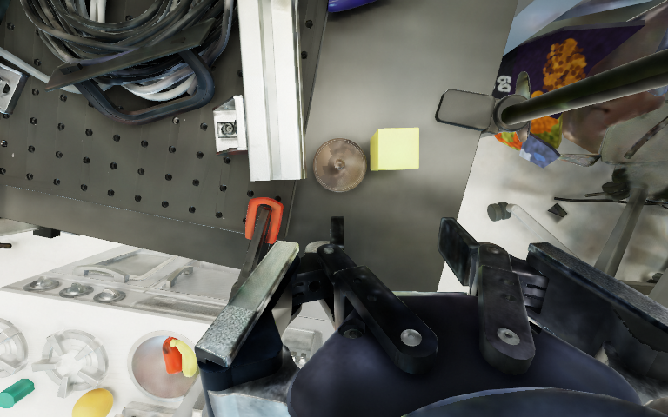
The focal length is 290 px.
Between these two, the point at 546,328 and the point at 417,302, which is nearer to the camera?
the point at 417,302

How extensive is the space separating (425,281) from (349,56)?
0.22 m

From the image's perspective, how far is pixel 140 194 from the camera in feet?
0.87

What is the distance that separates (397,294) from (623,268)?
1.35 m

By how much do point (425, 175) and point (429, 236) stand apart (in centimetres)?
5.9

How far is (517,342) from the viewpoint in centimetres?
7.3

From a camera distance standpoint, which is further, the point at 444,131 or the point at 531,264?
the point at 444,131

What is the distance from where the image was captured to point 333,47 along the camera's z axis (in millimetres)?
257

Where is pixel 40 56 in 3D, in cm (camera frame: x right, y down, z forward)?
(-25.7, -13.3, 25.2)

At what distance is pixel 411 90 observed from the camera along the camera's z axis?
26.1cm

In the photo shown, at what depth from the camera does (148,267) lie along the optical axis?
0.83 meters

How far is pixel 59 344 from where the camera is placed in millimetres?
573

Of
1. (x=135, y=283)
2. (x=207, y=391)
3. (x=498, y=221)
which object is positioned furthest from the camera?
(x=498, y=221)

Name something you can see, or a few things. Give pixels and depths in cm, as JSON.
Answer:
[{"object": "brown round lid", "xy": [350, 164], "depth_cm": 25.9}, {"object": "yellow block", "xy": [388, 155], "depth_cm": 20.8}]

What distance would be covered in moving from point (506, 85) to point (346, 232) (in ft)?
2.40

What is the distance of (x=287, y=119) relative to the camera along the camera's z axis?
215 mm

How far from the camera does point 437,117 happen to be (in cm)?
25.7

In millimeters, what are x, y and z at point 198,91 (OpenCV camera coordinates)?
(-113, -98, 240)
